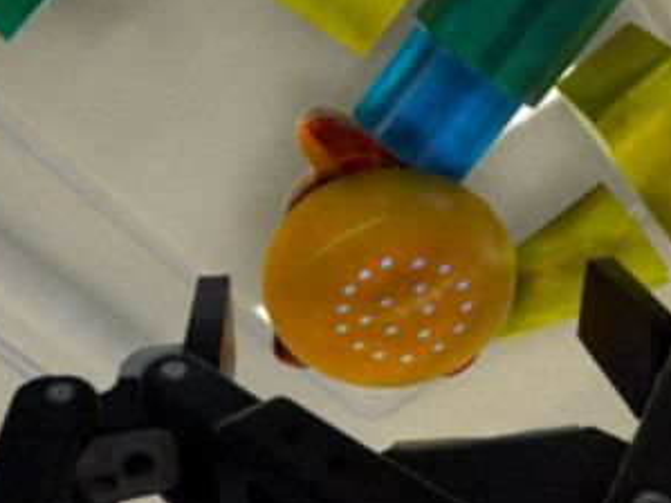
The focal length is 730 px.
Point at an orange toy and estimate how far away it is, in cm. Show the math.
Pixel: (360, 317)
Endpoints: (260, 278), (515, 278)
Apparent size = 515 - 260 = 255 px
Physical size ≈ 6.9 cm
Depth = focal length * physical size / apparent size = 730 * 6.9 / 255 = 19.8 cm
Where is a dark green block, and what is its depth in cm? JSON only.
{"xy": [526, 14], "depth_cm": 14.9}
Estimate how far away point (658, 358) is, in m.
0.127
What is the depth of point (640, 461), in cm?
8.3
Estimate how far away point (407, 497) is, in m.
0.080
